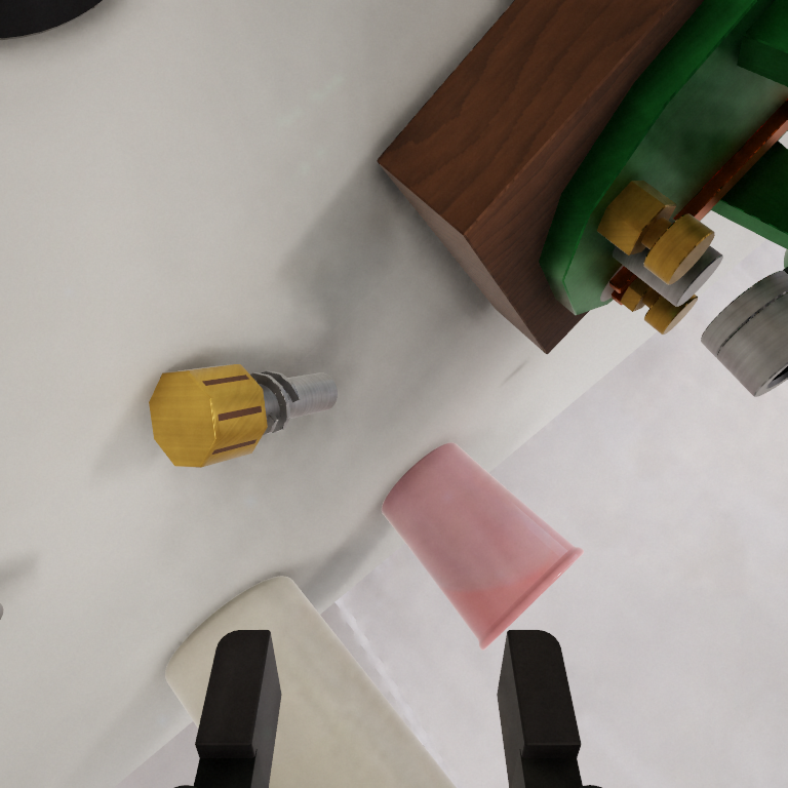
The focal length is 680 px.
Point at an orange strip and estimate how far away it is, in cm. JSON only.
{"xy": [702, 202], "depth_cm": 19.1}
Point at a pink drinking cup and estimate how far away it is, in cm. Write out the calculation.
Location: (491, 556)
Edge pixels: (407, 472), (534, 602)
Size in pixels = sqrt((534 - 407)^2 + (602 - 472)^2) = 182 px
True size: about 8.3 cm
Depth = focal length * true size / size in pixels = 680 * 8.3 / 182 = 31.0 cm
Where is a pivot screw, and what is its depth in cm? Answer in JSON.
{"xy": [208, 408], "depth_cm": 13.5}
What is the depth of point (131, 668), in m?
0.26
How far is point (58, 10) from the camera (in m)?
0.07
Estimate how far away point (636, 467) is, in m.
0.57
